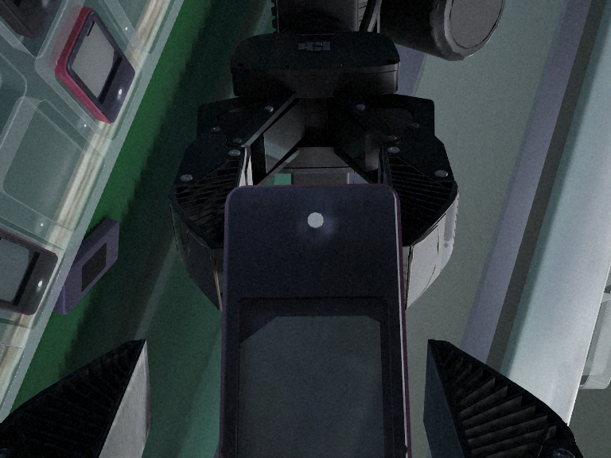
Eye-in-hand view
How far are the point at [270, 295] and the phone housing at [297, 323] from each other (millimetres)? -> approximately 11 mm
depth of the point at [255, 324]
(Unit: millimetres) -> approximately 209 mm
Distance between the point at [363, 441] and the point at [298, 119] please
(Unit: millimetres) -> approximately 166 mm
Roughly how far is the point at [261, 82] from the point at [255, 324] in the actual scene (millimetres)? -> approximately 138 mm
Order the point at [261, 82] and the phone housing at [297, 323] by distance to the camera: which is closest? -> the phone housing at [297, 323]
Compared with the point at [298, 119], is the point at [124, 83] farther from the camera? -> yes
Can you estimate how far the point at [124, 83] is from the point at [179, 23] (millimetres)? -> approximately 208 mm
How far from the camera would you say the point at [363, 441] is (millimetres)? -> approximately 198 mm
